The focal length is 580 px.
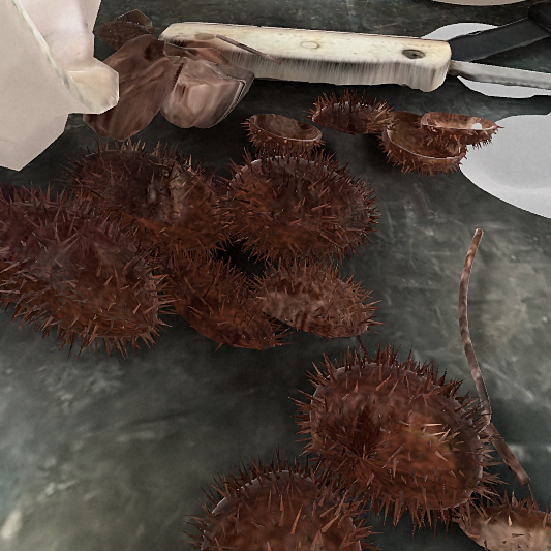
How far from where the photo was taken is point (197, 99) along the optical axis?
203 millimetres

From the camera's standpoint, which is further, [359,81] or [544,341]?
[359,81]

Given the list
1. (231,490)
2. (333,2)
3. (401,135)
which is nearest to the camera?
(231,490)

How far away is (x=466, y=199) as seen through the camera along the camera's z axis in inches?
8.22

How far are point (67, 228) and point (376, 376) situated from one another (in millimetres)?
82

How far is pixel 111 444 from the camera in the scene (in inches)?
6.03

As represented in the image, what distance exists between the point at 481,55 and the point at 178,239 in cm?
17.5

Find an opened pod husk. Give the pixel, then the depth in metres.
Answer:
[64,286], 0.133 metres

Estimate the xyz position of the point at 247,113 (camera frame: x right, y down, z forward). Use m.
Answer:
(-0.011, -0.066, 0.232)

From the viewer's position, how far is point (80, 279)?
13.3 centimetres

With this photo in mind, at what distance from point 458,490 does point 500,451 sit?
0.096ft

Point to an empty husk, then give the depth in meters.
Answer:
(538,542), 0.130 meters

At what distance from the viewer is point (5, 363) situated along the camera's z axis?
0.165m

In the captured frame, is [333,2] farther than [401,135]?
Yes

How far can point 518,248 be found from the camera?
7.72 inches

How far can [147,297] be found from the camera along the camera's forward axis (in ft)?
0.456

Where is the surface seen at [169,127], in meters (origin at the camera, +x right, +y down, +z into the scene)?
(-0.042, -0.058, 0.225)

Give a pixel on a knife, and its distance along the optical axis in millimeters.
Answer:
(534,27), 268 millimeters

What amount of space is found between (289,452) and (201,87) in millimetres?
126

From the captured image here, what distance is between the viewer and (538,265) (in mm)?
192
